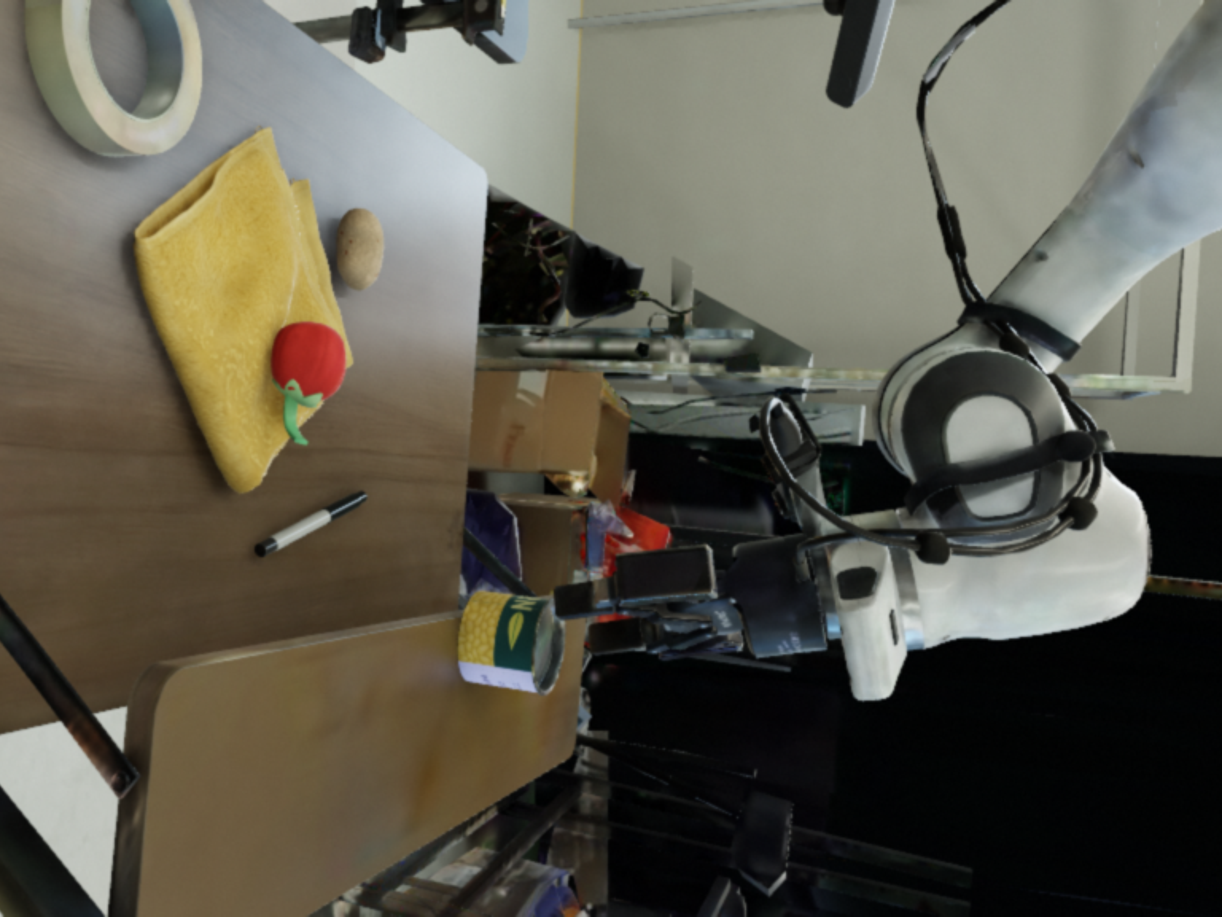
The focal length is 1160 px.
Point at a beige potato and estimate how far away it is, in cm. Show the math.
Location: (363, 250)
Opposite edges: (359, 208), (359, 291)
Size in the image = 291 - 208 = 83 px
Physical size ~ 6.0 cm
Distance from the camera = focal length * physical size / size in the image = 1160 * 6.0 / 83 = 83.9 cm
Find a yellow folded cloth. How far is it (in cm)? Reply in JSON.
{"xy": [241, 225], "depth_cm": 71.9}
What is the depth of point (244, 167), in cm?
72.8
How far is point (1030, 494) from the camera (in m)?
0.651
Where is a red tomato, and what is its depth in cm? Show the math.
Location: (307, 382)
Opposite edges: (274, 382), (341, 382)
Size in the image = 341 - 274 = 67 px
Physical size ~ 4.3 cm
Distance from the camera = focal length * physical size / size in the image = 1160 * 4.3 / 67 = 74.4 cm
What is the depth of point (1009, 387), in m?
0.651
